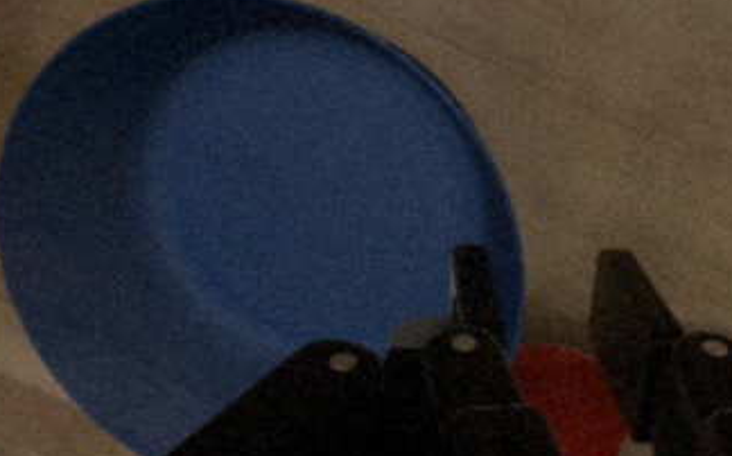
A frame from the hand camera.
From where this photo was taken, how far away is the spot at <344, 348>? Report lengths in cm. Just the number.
11.7
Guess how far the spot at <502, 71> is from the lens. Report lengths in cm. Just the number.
19.2
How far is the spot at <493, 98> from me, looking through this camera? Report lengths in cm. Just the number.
19.5
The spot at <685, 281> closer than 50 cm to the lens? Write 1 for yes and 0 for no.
1
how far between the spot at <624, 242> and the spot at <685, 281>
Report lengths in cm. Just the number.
1.9
